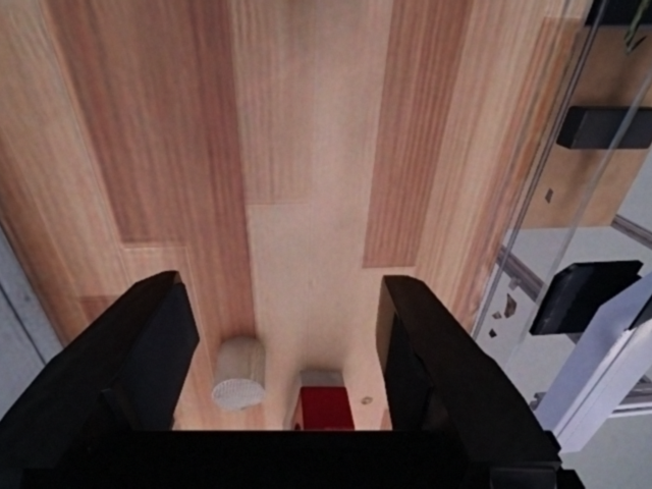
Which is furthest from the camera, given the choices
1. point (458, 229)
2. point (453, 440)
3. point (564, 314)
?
point (564, 314)

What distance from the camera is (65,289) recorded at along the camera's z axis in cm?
17.0

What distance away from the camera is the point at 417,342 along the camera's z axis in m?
0.068

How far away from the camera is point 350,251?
181mm

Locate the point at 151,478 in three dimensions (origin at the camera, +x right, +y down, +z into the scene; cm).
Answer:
(-2.8, 3.7, 5.4)

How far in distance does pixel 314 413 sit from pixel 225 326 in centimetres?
7.1

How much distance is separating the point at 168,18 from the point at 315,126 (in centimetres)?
6.4

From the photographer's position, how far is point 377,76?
0.138 meters

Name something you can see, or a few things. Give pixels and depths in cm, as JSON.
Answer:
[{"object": "cylinder", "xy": [243, 375], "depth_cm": 18.0}]

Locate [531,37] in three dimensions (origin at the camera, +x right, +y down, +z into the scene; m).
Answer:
(0.082, -0.083, 0.139)

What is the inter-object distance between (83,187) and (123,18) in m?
0.070

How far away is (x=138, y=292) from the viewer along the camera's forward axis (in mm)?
79

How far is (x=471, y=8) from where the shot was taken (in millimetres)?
130

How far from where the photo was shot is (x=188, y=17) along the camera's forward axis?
120 mm

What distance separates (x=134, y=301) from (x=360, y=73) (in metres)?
0.116

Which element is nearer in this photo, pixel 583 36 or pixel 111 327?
pixel 111 327

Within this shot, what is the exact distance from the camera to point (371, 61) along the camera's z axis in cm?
13.5

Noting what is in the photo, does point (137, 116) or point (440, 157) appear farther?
point (440, 157)
